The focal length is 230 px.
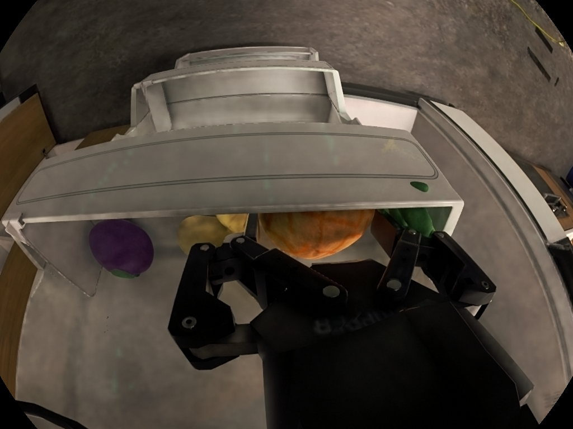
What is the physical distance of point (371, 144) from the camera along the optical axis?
0.150 m

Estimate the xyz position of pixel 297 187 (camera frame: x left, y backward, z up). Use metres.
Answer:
(-0.006, -0.117, 0.014)

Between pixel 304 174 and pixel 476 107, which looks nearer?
pixel 304 174

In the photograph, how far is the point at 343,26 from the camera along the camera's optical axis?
698mm

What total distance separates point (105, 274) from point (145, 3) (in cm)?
104.1

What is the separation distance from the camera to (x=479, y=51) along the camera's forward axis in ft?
2.213

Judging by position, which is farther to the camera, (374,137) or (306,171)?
(374,137)

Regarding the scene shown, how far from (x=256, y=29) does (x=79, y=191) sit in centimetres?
94.0

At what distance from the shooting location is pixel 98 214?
9.9cm

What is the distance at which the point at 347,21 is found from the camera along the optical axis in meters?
0.679

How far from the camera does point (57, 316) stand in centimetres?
15.7

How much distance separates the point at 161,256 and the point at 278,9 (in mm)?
952

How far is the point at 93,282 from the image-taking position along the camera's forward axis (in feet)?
0.633

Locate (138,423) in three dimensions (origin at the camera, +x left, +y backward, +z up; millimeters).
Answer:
(163, -133, -230)

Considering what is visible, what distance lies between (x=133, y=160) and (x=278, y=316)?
14.1 centimetres

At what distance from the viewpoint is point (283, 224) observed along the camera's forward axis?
142 mm

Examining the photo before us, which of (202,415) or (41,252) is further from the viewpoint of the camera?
(202,415)
